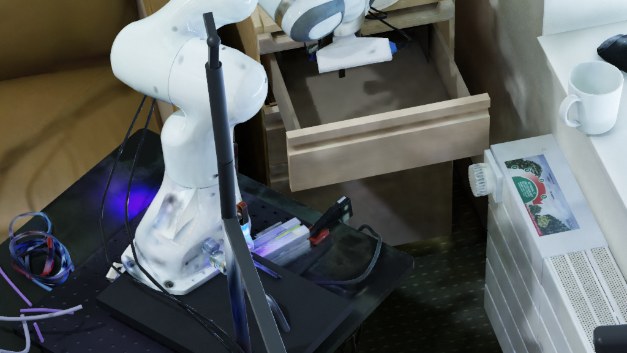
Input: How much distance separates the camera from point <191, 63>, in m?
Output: 2.77
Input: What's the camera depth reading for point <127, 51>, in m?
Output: 2.81
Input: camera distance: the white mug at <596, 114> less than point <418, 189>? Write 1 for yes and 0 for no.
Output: 1
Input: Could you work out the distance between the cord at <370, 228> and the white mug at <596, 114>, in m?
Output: 0.43
